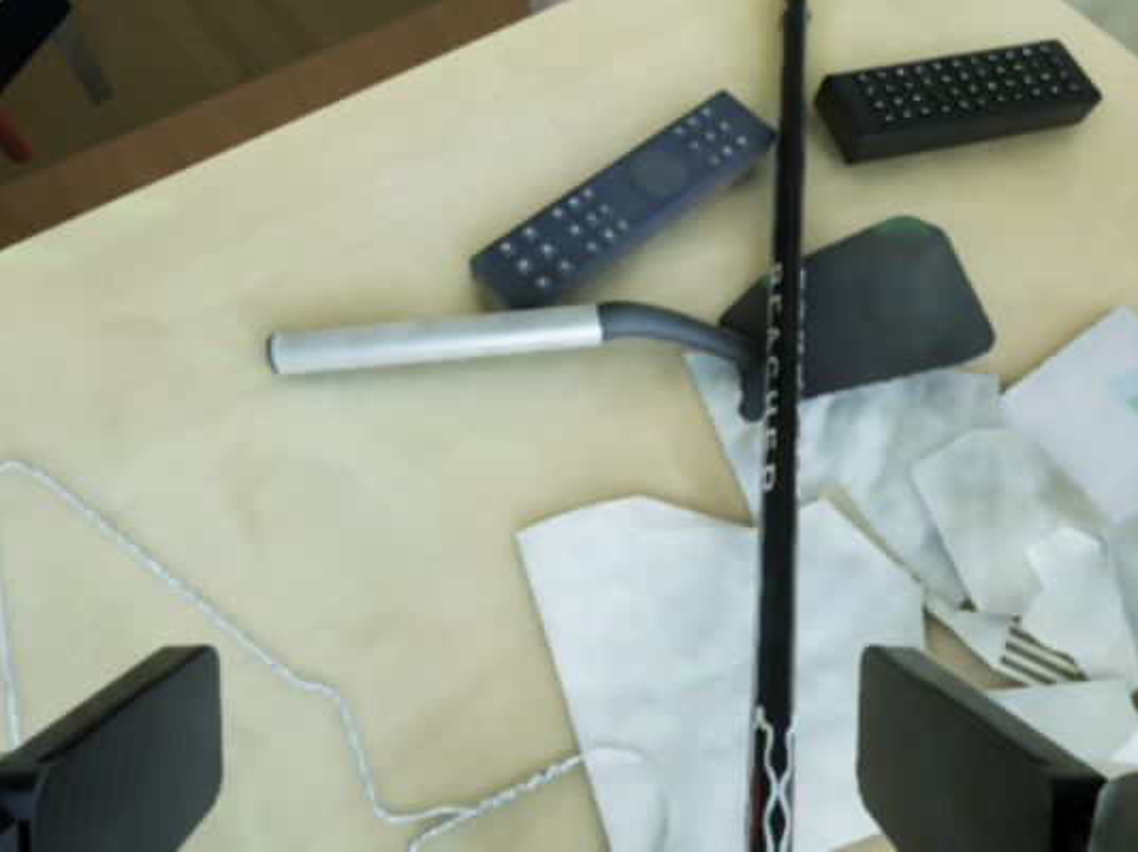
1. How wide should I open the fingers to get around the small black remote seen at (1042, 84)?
about 5.6 centimeters
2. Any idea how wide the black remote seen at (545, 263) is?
about 4.6 centimeters
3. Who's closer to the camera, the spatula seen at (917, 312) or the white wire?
the white wire
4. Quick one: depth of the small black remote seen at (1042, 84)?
about 45.7 centimeters
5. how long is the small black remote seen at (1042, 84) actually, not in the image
about 16.5 centimeters
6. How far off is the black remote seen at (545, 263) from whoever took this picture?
about 38.7 centimeters
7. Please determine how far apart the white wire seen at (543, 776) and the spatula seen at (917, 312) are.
about 27.6 centimeters
